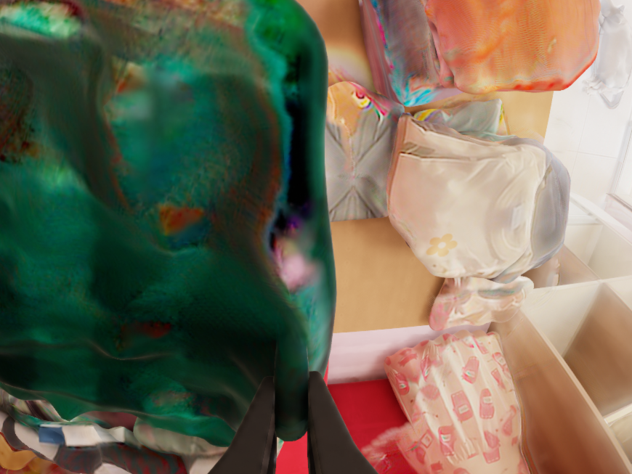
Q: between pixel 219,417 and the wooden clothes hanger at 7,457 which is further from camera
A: the wooden clothes hanger at 7,457
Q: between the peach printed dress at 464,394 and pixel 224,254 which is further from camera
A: the peach printed dress at 464,394
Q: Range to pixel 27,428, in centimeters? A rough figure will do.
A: about 17 cm
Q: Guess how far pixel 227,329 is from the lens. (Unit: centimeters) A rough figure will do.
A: about 11 cm
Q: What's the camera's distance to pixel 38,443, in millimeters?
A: about 169 mm
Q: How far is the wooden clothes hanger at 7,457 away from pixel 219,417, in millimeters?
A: about 891 mm
